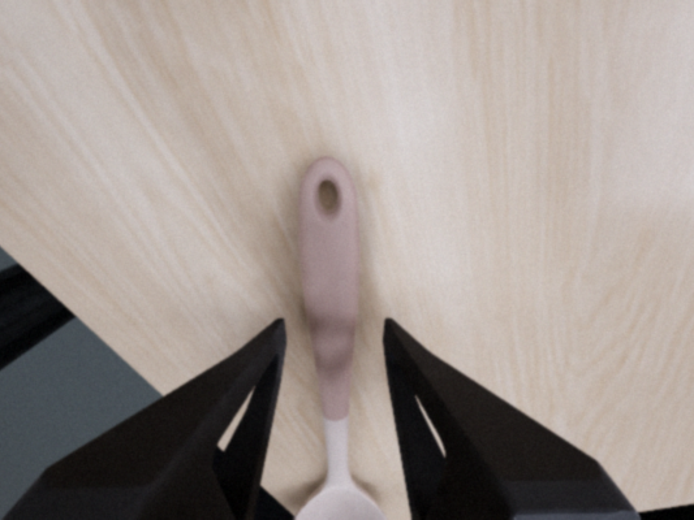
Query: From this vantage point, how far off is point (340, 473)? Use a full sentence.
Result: Along the camera's viewing axis, point (340, 473) is 16.0 centimeters out.
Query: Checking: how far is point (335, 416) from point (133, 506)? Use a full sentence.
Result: Taking depth into account, point (335, 416) and point (133, 506) are 11.2 centimeters apart.
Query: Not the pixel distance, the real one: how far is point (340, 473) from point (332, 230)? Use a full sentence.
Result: The distance from point (340, 473) to point (332, 230) is 16.6 centimeters.
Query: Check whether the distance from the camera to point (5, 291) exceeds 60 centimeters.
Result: No
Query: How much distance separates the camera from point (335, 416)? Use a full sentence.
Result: The camera's distance to point (335, 416) comes out to 13.1 centimeters.
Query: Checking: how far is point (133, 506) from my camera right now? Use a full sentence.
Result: Along the camera's viewing axis, point (133, 506) is 3.3 centimeters out.
